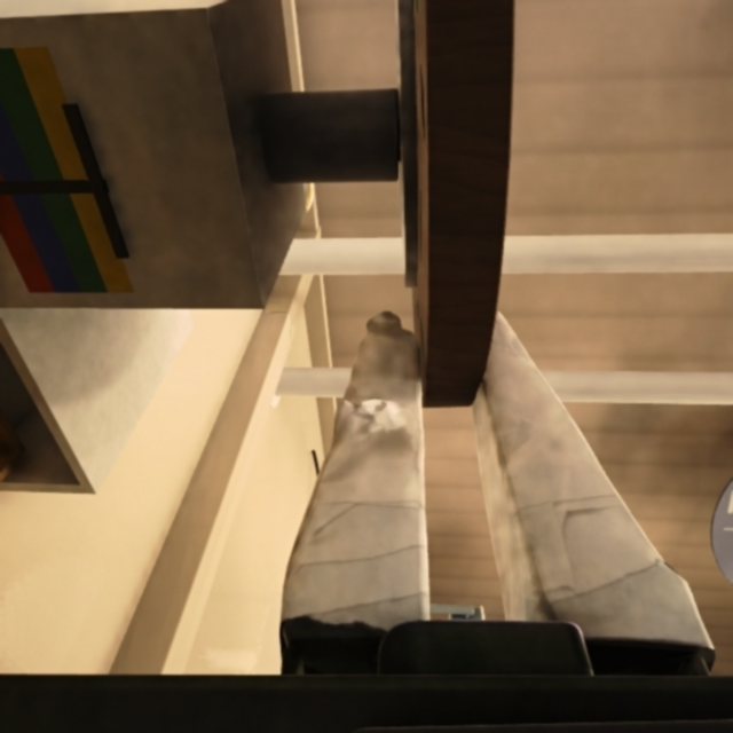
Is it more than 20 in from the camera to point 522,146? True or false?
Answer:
true
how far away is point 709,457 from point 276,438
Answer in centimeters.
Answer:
Straight line: 72.9 cm.
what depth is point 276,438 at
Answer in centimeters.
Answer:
Close to 63.2 cm.
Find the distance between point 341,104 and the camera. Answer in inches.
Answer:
Roughly 5.2 in from the viewpoint.
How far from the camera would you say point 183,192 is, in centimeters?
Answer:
12.1 cm.
